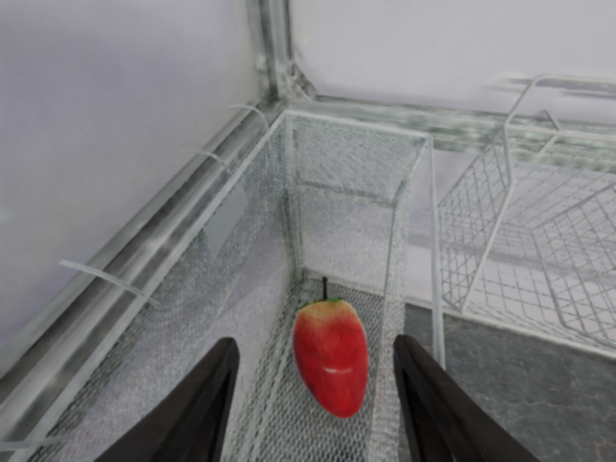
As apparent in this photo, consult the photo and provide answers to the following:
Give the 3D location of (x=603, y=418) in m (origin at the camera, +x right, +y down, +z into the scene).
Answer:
(0.481, 0.305, 0.373)

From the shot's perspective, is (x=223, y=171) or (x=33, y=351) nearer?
(x=33, y=351)

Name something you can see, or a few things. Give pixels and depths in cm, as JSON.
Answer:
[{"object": "white mesh basket", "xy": [215, 232], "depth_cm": 15.2}, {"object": "red fruit", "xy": [327, 377], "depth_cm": 14.6}, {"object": "white wire rack", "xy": [502, 130], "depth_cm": 18.4}]

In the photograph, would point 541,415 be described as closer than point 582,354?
Yes

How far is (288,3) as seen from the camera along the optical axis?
18.4 centimetres

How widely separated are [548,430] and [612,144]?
1.480ft

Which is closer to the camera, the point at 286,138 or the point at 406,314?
the point at 286,138

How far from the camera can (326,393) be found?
146 millimetres

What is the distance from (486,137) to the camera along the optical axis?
0.209 metres

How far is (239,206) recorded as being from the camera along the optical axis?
0.573 ft

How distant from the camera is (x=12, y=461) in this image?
73 mm

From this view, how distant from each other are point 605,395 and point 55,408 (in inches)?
27.89

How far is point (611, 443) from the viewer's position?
0.355 metres

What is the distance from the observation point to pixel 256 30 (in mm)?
188

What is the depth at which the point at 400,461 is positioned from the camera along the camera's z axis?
1.136 ft

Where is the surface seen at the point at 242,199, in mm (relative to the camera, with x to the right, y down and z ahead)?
(-51, -24, 177)

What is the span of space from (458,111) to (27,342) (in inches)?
12.52

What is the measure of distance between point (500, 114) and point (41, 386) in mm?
338
